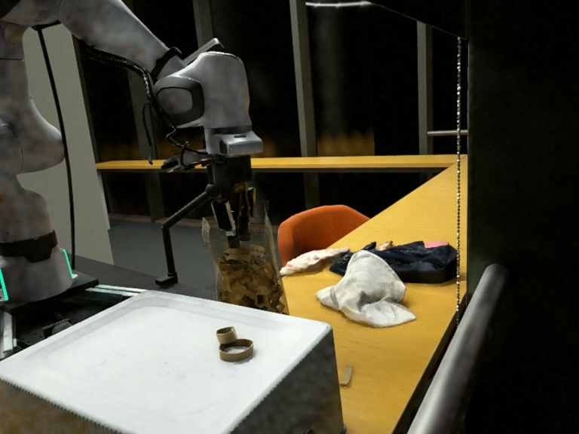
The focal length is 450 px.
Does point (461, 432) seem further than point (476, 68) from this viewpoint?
Yes

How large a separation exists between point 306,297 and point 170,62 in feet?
1.969

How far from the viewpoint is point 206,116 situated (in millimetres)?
809

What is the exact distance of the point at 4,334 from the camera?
89.6cm

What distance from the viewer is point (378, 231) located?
1.568 metres

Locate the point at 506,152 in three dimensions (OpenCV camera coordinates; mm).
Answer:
(318, -95, 666)

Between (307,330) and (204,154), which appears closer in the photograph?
(307,330)

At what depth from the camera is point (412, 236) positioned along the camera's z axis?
1.476 m

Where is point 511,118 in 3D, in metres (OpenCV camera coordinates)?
(0.319, -0.141, 0.652)

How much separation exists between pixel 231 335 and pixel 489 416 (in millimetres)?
510

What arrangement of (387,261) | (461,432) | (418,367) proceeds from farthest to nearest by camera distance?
(461,432)
(387,261)
(418,367)

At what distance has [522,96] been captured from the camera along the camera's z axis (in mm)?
638

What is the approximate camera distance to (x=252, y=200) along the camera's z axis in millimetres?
921

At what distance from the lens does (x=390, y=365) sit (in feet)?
2.547

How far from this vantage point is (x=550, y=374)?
710 mm

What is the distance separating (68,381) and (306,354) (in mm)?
275

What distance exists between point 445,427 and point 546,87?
48.2 centimetres
